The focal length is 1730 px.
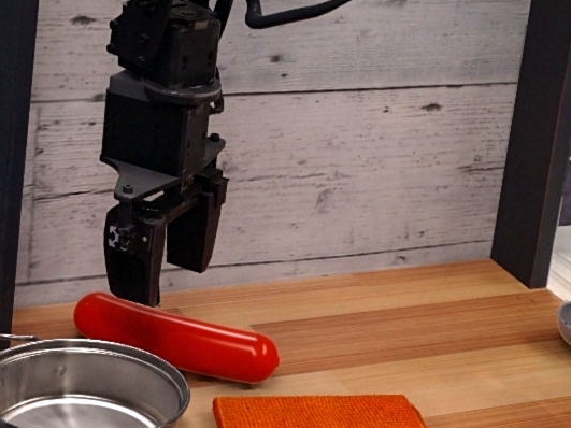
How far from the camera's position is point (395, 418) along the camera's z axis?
2.858 ft

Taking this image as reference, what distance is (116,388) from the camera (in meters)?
0.873

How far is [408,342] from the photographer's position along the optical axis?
97.5 centimetres

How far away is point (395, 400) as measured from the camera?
0.887 meters

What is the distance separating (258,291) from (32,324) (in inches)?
5.48

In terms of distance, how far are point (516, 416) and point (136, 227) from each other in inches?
8.96

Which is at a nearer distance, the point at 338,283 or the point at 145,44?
the point at 145,44

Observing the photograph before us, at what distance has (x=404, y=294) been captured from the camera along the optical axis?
1035mm

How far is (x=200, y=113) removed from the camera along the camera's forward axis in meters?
0.858

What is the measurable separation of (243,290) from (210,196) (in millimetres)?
133

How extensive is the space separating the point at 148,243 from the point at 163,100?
6.9 cm

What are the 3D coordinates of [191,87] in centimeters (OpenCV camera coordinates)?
(-4.5, -6.1, 84.6)

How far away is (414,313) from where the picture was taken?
101.1 centimetres

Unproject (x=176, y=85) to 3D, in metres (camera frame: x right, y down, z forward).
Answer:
(-0.052, -0.062, 0.839)

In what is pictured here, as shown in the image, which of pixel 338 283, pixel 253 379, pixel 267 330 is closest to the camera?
pixel 253 379

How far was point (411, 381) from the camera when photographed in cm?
93.2

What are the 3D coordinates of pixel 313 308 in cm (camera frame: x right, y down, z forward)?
(1.6, 5.4, 100.4)

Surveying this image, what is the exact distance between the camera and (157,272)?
2.816 feet

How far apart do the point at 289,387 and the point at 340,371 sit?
3.6cm

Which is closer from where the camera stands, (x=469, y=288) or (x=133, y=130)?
(x=133, y=130)

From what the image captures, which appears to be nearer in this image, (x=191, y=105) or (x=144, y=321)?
(x=191, y=105)

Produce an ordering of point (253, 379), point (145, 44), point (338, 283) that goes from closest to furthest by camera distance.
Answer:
point (145, 44), point (253, 379), point (338, 283)

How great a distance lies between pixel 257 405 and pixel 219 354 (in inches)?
1.59
